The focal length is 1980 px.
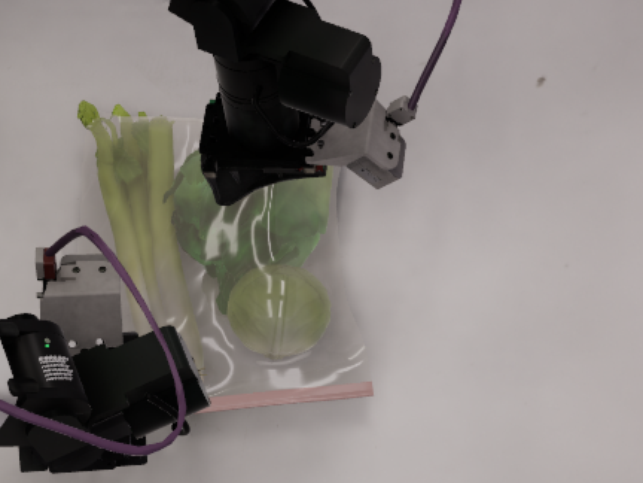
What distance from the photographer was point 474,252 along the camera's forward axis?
1.739 meters

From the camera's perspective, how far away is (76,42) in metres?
1.865

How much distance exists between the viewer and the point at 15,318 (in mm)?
1337

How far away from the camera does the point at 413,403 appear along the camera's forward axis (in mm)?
1656

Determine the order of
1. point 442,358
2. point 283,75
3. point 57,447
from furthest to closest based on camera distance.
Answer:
point 442,358 → point 283,75 → point 57,447

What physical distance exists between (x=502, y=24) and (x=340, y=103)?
47.4 cm

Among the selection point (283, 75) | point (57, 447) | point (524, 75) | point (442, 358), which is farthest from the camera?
point (524, 75)

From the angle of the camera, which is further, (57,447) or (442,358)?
(442,358)

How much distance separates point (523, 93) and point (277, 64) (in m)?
0.435

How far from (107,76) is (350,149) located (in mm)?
393

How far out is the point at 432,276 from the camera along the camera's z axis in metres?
1.725

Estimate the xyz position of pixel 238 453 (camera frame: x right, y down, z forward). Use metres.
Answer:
(-0.068, 0.175, 1.629)

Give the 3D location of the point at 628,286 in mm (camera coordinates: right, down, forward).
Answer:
(267, 39, 1720)

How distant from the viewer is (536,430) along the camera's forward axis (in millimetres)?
1642

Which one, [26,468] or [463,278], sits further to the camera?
[463,278]

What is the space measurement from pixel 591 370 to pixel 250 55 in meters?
0.426

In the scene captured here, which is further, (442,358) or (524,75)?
(524,75)

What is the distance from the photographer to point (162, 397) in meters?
1.367

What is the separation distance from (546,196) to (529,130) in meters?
0.074

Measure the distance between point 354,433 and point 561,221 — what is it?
0.924 feet

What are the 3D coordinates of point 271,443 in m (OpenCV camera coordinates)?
(-0.041, 0.167, 1.634)

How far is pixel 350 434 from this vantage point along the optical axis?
5.377 ft

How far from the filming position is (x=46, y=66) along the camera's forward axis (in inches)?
72.81
